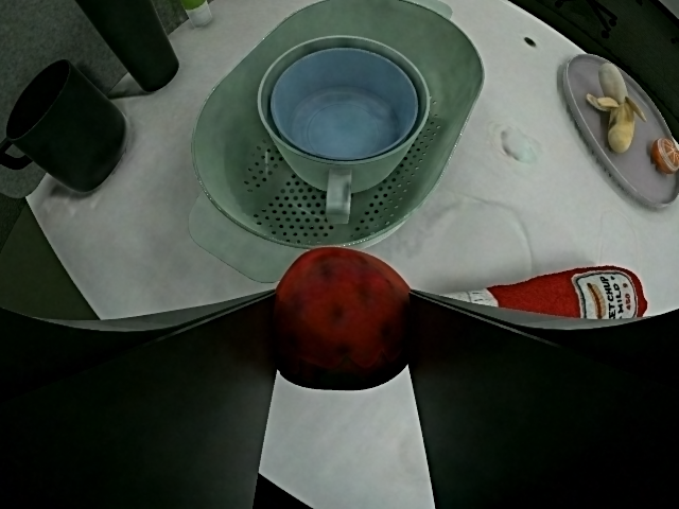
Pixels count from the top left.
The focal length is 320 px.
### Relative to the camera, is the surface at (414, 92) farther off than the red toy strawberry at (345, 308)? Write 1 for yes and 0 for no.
1

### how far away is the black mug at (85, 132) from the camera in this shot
Roughly 23.2 cm.

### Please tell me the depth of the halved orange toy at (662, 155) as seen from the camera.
28.3 cm, roughly.

